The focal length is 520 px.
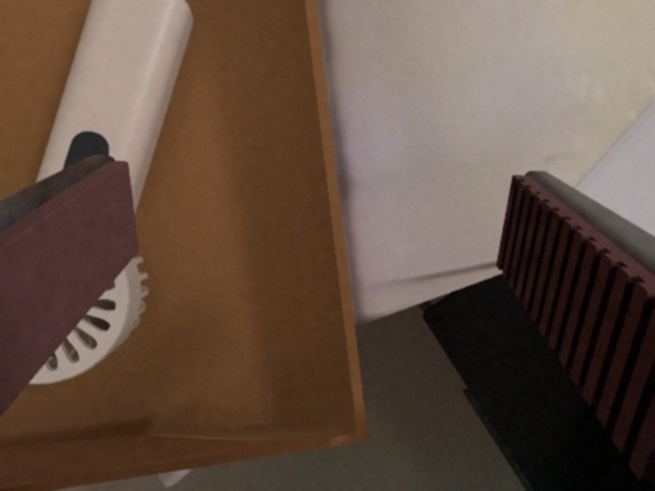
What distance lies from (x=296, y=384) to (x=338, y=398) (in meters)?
0.021

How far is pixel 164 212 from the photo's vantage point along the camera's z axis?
22.0 cm

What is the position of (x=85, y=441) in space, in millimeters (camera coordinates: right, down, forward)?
(-107, 87, 231)

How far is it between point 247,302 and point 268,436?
0.186 ft

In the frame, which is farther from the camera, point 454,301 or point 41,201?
point 454,301

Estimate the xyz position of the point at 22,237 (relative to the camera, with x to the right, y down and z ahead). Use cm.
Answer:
(-3.9, -0.1, 6.6)

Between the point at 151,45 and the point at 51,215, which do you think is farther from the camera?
the point at 151,45

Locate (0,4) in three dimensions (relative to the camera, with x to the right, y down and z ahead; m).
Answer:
(-0.127, -0.093, 0.202)

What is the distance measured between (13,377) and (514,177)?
87 millimetres

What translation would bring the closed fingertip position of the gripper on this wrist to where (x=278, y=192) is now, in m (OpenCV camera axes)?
(-0.019, -0.012, 0.109)

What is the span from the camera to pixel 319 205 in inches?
8.90

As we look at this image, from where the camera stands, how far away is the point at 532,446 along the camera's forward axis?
81.9 cm

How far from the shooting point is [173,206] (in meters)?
0.220

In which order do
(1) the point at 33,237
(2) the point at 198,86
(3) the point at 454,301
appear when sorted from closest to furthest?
(1) the point at 33,237 < (2) the point at 198,86 < (3) the point at 454,301

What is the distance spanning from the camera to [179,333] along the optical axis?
0.229 m

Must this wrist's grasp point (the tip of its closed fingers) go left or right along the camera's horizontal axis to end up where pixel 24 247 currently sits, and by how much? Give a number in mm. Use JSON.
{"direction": "left", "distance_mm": 37}

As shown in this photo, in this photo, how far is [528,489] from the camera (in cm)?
102.3

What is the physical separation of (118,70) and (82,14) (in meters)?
0.045

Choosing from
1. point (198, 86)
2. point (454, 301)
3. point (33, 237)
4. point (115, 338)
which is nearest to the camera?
point (33, 237)

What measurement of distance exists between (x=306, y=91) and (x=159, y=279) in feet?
0.333

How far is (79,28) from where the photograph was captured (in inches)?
8.12

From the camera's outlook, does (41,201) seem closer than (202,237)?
Yes

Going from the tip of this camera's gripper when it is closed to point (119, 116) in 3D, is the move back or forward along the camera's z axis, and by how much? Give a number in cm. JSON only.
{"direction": "forward", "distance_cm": 6.8}

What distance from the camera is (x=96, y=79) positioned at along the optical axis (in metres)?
0.181

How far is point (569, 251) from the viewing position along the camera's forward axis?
0.078 metres

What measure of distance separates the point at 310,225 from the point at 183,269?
2.27 inches

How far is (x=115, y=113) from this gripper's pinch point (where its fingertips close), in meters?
0.105
